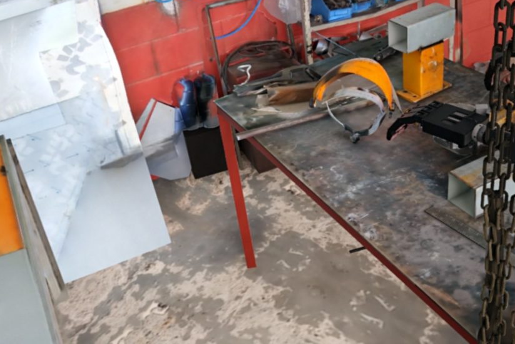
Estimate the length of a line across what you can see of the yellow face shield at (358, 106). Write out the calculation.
True size ≈ 25.3 cm
Endpoints: (333, 67), (374, 131)
Size in the image = √((374 − 333)² + (131 − 67)²) = 76 px
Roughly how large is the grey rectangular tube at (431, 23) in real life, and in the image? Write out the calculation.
True size ≈ 23.2 cm
Endpoints: (388, 40), (455, 15)
Size in the image = √((455 − 388)² + (40 − 15)²) = 72 px
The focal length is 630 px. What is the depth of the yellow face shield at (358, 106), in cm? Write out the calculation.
Distance = focal length × true size / size in the image = 630 × 25.3 / 76 = 209.7 cm
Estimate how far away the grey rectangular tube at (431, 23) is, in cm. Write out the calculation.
Distance = focal length × true size / size in the image = 630 × 23.2 / 72 = 203.0 cm
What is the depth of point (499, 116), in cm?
191.1
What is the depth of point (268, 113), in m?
2.336
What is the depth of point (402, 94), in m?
2.265
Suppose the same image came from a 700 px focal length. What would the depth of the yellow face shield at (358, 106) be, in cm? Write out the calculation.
Distance = focal length × true size / size in the image = 700 × 25.3 / 76 = 233.0 cm
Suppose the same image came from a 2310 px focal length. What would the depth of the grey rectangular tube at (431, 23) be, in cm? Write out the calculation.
Distance = focal length × true size / size in the image = 2310 × 23.2 / 72 = 744.3 cm
